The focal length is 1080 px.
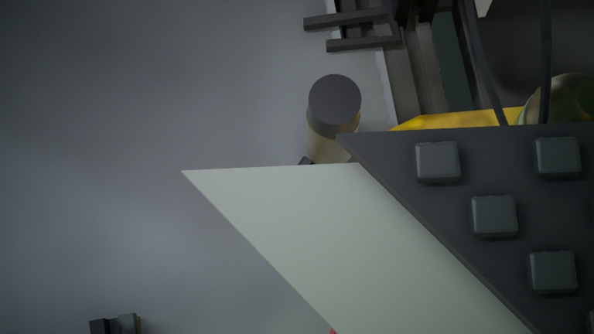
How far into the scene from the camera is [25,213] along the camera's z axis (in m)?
0.738

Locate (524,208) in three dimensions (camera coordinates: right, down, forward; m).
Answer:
(0.081, 0.015, 0.389)

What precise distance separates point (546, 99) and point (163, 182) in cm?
35.8

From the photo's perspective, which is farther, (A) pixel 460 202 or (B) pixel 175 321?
(B) pixel 175 321

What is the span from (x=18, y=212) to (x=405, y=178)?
41.6 centimetres

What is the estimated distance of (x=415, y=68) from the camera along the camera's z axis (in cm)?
77.6

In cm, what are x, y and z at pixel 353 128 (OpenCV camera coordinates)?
(3.5, -2.4, 67.6)

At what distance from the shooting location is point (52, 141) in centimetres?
75.0

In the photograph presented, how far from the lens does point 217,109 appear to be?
2.479 feet

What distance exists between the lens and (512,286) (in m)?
0.380

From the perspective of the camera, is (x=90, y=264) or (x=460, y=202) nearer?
(x=460, y=202)

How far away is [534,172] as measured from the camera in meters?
0.392

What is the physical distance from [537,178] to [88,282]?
16.15 inches

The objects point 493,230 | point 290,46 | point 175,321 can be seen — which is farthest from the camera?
point 290,46

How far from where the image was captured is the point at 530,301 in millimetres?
378

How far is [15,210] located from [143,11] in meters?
0.167

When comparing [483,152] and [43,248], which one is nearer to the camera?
[483,152]

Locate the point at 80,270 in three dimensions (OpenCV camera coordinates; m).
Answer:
(-0.146, 0.070, 0.728)

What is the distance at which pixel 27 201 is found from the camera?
0.740 m

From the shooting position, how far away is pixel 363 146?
1.298ft

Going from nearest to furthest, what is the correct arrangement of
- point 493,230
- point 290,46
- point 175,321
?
point 493,230 → point 175,321 → point 290,46

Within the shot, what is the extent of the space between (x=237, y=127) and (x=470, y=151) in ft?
1.223

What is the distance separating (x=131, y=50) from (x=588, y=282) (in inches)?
18.15
